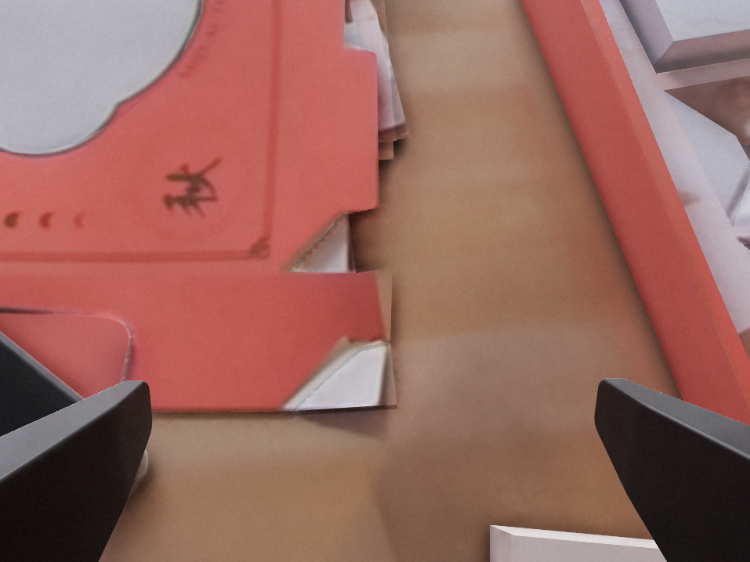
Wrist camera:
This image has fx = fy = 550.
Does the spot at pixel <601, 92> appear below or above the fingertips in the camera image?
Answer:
The spot at pixel <601, 92> appears above the fingertips in the camera image.
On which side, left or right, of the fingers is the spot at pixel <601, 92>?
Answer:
Right, as far as I can tell.
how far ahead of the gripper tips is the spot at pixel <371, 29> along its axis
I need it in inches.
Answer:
About 10.9 inches, forward only.
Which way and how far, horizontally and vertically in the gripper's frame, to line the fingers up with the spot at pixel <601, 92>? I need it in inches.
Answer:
It's 5.2 inches to the right and 2.6 inches up.
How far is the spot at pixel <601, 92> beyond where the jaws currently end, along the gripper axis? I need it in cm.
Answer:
20.3 centimeters.
